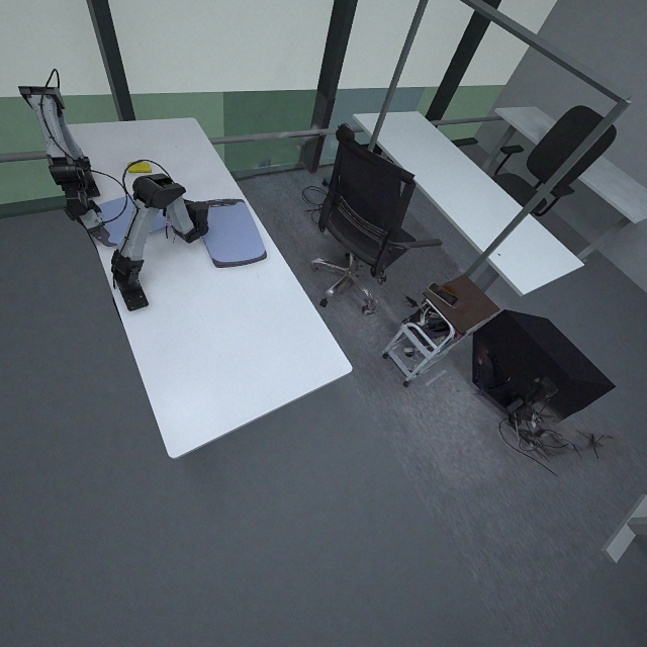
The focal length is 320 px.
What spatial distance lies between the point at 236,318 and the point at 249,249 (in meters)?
0.352

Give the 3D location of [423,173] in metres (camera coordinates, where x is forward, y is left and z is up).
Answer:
(2.127, -0.652, 0.984)

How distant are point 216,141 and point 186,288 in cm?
162.7

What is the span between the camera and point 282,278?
138.6cm

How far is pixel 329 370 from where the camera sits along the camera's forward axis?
3.962 feet

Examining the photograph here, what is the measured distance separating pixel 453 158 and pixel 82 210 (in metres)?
2.294

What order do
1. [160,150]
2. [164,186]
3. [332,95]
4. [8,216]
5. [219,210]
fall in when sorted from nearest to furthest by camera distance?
[164,186], [219,210], [160,150], [8,216], [332,95]

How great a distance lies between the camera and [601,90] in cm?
118.0

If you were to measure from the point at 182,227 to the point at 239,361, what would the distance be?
0.538m

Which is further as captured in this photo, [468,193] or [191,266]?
[468,193]

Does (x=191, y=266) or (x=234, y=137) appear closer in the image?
(x=191, y=266)

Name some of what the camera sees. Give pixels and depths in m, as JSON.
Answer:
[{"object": "blue cutting board", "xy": [229, 235], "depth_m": 1.426}]

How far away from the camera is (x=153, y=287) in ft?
4.023

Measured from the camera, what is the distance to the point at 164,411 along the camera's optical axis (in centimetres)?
100.8

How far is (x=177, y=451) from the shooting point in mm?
960

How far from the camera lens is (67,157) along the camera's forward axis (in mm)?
1049

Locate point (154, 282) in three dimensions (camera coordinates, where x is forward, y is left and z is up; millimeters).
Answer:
(1238, 646, 156)

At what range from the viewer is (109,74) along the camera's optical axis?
179.3 cm
